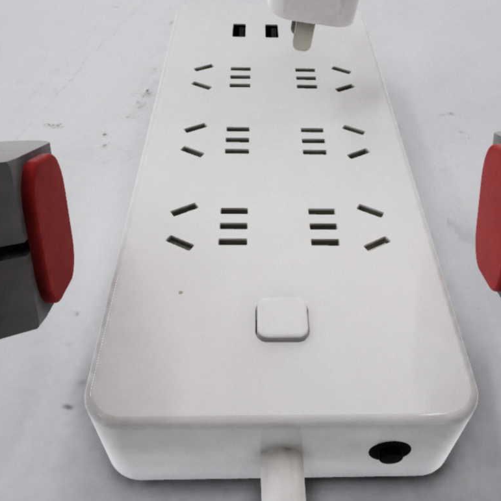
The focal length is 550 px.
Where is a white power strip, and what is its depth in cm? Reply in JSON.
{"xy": [271, 342], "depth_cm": 12.6}
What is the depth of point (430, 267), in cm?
14.4
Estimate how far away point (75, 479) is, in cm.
13.4
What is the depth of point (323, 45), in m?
0.228
